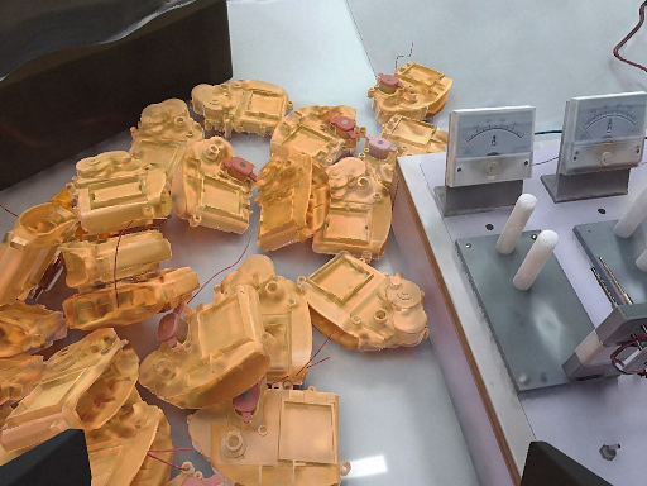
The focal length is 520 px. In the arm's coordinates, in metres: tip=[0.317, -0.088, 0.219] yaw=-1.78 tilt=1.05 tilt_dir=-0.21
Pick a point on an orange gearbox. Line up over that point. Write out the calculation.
Orange gearbox: at (196, 358)
Going straight down, the gripper lands: below the picture
Error right in the picture ≈ -0.077 m
Error up in the picture ≈ 0.125 m
Picture right, in the arm's axes = (cos(yaw), sin(yaw)) = (cos(-1.78), sin(-1.78)) = (-0.208, -0.978)
Picture up, in the arm's axes = (-sin(yaw), cos(yaw)) = (0.978, -0.208)
Move = error right × picture right + error up × picture up = -0.077 × (-0.208, -0.978) + 0.125 × (0.978, -0.208) = (0.138, 0.049) m
Goal = tip + move = (0.317, -0.088) + (0.138, 0.049) = (0.455, -0.039) m
Distance to move = √(0.138² + 0.049²) = 0.146 m
Lined up before the move (within 0.02 m)? 0.146 ≥ 0.02, so no
